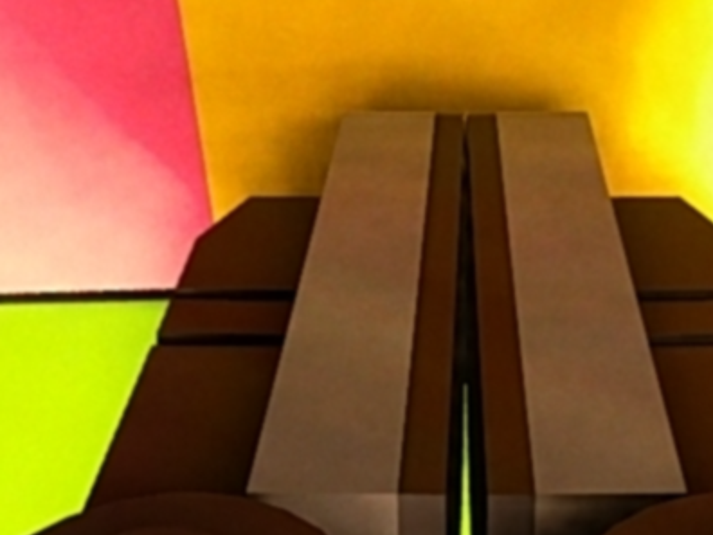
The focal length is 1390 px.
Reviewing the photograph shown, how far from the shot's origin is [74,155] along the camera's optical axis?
8.3cm

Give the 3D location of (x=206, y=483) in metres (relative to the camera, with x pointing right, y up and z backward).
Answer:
(-0.006, -0.008, -0.054)

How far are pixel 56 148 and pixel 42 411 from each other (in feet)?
0.076

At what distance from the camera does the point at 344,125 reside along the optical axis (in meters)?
0.074

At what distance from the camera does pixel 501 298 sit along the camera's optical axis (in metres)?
0.057

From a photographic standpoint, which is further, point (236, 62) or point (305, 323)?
point (236, 62)

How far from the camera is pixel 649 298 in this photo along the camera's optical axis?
0.066 metres

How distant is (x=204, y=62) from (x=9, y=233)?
18 mm

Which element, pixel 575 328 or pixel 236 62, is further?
pixel 236 62

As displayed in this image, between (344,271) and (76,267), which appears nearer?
(344,271)

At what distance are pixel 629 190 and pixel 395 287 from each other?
2.8cm

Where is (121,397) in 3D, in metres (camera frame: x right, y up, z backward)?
(-0.016, -0.009, -0.097)

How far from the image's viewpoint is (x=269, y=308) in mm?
65

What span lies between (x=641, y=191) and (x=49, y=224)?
1.42 inches

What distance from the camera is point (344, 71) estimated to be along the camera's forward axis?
3.07 inches

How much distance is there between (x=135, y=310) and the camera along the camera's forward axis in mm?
91

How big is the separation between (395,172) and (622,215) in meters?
0.013

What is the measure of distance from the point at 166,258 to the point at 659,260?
33 mm

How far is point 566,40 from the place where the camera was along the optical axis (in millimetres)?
76

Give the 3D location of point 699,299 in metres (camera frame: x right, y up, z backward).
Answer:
(0.016, -0.002, -0.065)

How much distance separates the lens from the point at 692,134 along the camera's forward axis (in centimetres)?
7.9
